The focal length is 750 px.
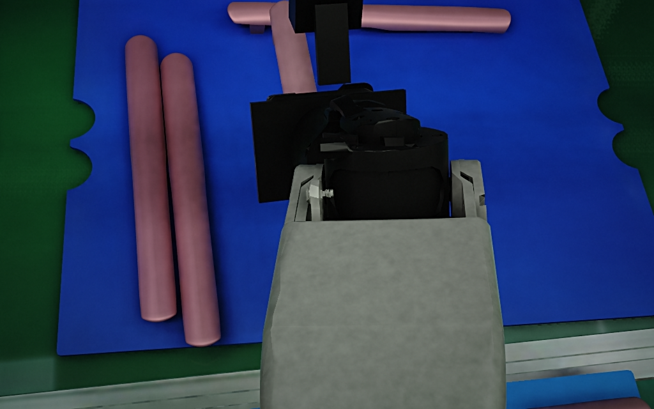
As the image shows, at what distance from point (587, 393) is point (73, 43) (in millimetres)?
519

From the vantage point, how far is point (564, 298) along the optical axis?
0.606 m

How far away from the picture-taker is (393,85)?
68.9 centimetres

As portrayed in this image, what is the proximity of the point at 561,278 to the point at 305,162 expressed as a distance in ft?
0.958

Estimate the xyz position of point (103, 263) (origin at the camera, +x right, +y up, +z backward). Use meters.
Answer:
(-0.172, -0.046, -0.578)

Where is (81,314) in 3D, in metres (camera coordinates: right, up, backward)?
(-0.183, -0.082, -0.558)

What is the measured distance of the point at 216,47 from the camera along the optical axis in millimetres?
688

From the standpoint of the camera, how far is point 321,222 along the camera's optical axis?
32.5 centimetres

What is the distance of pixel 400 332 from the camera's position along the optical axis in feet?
0.909

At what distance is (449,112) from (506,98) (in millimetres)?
58

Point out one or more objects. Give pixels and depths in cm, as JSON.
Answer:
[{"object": "pink tube", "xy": [148, 80], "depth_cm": 64.6}, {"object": "pink rod", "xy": [389, 22], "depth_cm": 70.6}]

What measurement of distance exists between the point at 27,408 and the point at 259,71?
1.116ft

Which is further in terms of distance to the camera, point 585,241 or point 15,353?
point 585,241

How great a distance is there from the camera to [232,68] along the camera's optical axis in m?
0.679

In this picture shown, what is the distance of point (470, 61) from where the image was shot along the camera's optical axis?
712 millimetres

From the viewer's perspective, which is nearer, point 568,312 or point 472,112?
point 568,312

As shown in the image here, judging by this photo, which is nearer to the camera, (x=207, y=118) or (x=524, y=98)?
(x=207, y=118)

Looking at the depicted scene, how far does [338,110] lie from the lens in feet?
1.292
